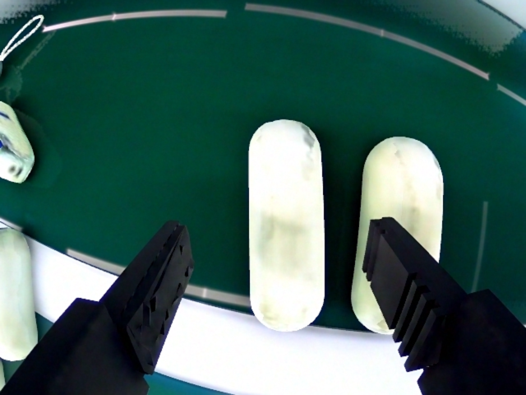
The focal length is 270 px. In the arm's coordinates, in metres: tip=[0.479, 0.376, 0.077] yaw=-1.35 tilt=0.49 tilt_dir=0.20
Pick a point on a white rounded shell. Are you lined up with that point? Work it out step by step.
White rounded shell: at (296, 196)
Going straight down, the gripper lands at: (279, 243)
Gap right in the image ≈ 0.006 m
Gap up in the image ≈ 0.017 m
Image right, in the arm's axes = (cos(yaw), sin(yaw)) = (cos(-1.35), sin(-1.35)) = (0.219, -0.976)
Image up, in the arm's axes = (-sin(yaw), cos(yaw)) = (0.976, 0.219)
Move = gap right × image right + gap up × image up = 0.006 × (0.219, -0.976) + 0.017 × (0.976, 0.219) = (0.018, -0.002) m
Goal = tip + move = (0.479, 0.376) + (0.018, -0.002) = (0.497, 0.374) m
Distance to move = √(0.018² + (-0.002)²) = 0.018 m
Lined up (within 0.02 m)? 0.018 < 0.02, so yes
